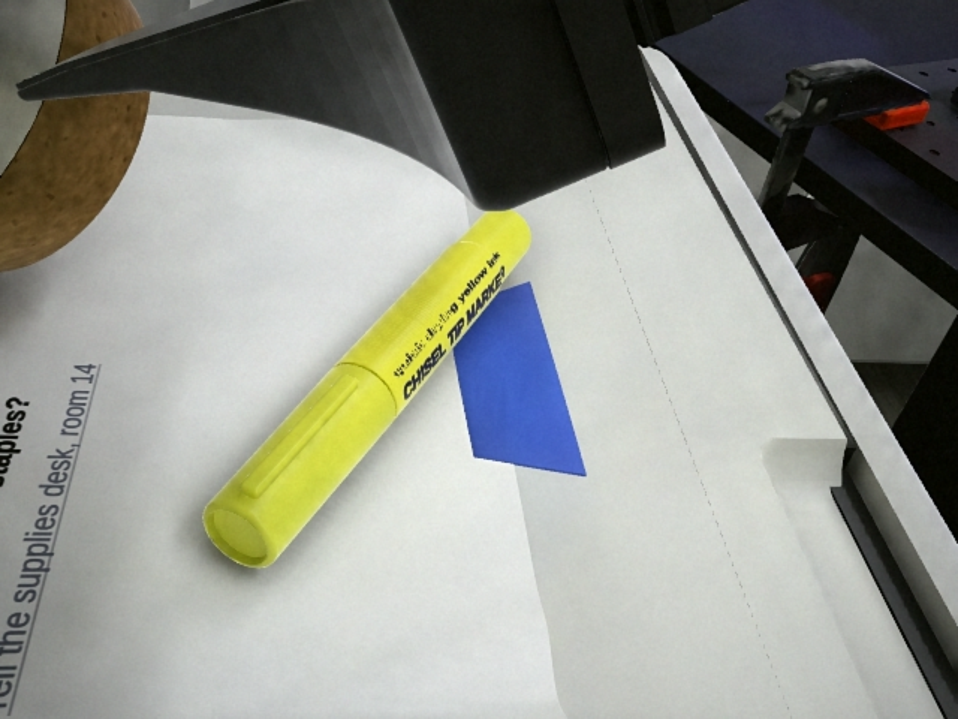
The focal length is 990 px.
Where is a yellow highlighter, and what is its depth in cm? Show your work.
Pixel: (412, 352)
Edges: (414, 281), (469, 327)
Span in pixels = sqrt((469 - 414)^2 + (327 - 281)^2) = 72 px
True span: about 1.6 cm
Distance = focal length * true span / span in pixels = 990 * 1.6 / 72 = 22.0 cm
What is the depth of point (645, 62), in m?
0.381
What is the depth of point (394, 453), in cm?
20.5
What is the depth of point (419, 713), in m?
0.159
